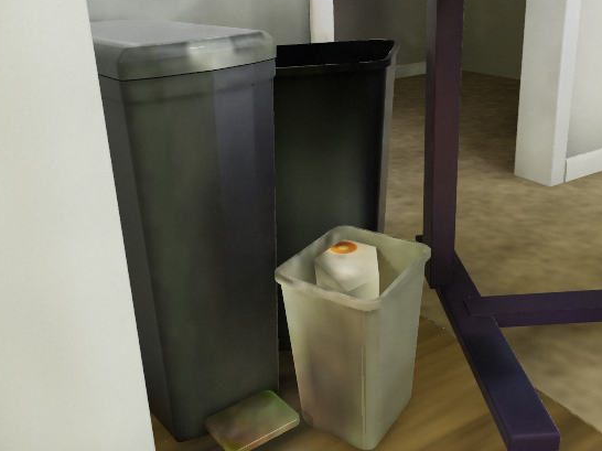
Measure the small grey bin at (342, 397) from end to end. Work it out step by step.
Physical size ≈ 33.5 cm
Edge pixels: (328, 434), (357, 227)
Size in pixels = √((357 - 328)² + (434 - 227)²) = 209 px
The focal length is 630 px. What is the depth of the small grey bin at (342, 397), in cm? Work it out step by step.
Distance from the camera = focal length · physical size / size in pixels = 630 · 33.5 / 209 = 101.0 cm
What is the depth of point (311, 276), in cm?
102.4
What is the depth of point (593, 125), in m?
2.052
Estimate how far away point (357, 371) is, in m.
0.911
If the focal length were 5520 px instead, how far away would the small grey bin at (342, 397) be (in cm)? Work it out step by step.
Distance from the camera = focal length · physical size / size in pixels = 5520 · 33.5 / 209 = 884.8 cm
